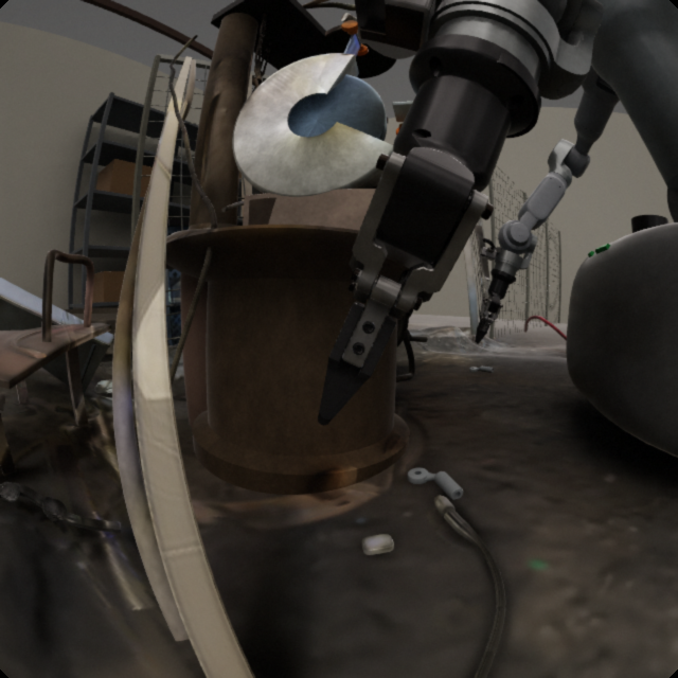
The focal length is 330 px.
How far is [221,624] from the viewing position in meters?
0.10

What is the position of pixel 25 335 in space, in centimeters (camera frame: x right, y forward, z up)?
(-33.8, 23.7, 0.4)

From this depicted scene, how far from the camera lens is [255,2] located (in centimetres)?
36.8

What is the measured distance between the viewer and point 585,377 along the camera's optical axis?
1.073ft

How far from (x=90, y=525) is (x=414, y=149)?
1.030 ft

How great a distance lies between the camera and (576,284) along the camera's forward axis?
1.279 ft

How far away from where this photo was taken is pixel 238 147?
315 millimetres

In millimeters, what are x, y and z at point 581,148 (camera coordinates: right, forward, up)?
(692, 638, 543)

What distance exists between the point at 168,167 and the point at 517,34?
0.33 m

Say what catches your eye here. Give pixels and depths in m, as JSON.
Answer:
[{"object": "long cream strip", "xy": [154, 356], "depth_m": 0.170}, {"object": "white connector", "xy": [415, 477], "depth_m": 0.310}, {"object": "cable", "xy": [444, 505], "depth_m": 0.241}, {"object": "pink metal bracket", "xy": [21, 352], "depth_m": 0.206}]

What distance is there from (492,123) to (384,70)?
2.515 ft

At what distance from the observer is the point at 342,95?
29.9 cm

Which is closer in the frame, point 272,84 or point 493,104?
point 493,104

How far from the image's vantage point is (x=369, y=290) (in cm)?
12.4

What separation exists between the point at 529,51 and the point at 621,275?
0.841ft

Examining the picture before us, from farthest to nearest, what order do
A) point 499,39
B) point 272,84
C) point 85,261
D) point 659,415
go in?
point 272,84, point 85,261, point 659,415, point 499,39

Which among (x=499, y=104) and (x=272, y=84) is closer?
(x=499, y=104)

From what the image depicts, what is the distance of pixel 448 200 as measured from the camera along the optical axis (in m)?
0.10
